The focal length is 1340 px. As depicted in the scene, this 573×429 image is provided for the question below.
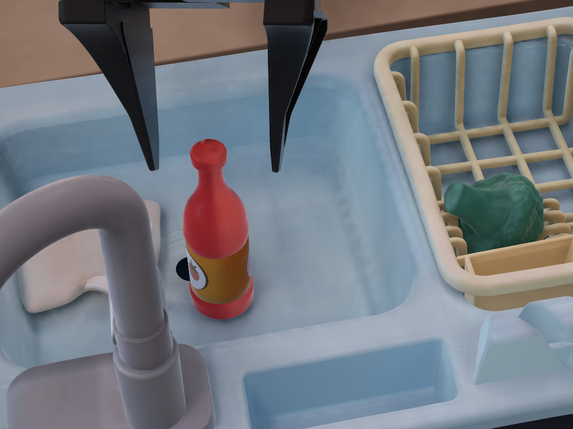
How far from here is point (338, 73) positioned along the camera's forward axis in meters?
0.742

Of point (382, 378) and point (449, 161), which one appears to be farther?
point (449, 161)

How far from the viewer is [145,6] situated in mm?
642

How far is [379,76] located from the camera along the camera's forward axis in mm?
727

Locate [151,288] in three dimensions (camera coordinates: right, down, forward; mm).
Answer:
(-52, 28, 513)

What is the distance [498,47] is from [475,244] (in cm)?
14.2

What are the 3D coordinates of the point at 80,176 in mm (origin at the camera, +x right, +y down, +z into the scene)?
(-72, -13, 470)

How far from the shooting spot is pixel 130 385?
0.547m

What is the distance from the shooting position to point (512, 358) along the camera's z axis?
0.593 meters

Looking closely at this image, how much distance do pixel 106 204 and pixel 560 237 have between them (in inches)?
10.34

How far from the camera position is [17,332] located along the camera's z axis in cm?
66.8

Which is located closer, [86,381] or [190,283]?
[86,381]

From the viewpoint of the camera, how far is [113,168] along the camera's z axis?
2.514 ft

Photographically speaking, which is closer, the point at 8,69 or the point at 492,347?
the point at 492,347

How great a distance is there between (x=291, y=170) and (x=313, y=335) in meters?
0.171

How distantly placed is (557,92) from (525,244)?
16.9 centimetres

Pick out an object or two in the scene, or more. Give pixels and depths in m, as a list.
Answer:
- red bottle [212, 263]: 0.661 m
- gray faucet spout [48, 223]: 0.454 m
- yellow dish rack [544, 272]: 0.627 m

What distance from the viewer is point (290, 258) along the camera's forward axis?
2.372 ft
